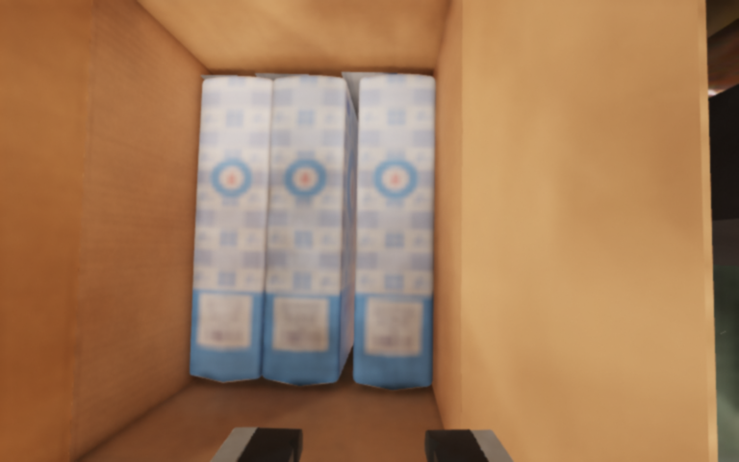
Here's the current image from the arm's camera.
Point <459, 20> is how far from the camera (millimeters)? Leave out the unit.
258
Is distance camera to the long checkered pack seen at <389, 306> smaller than 200 mm?
Nope.
Nearer to camera: point <574, 252>, or point <208, 104>?
point <574, 252>
Say the depth of point <375, 295>. (Unit: millimeters) Leave out the unit.
389
What is the depth value of point <315, 378> (millimeters)? Leave out the unit.
390
What's the depth to point <571, 133> (millimeters)? Leave out the unit.
150
Measure the long checkered pack seen at <389, 306> to point <571, 133>, straight line. (Unit: millimeters) Leave out the unit.
276
Is point <570, 167> at less than 81 mm from the camera?
Nope.
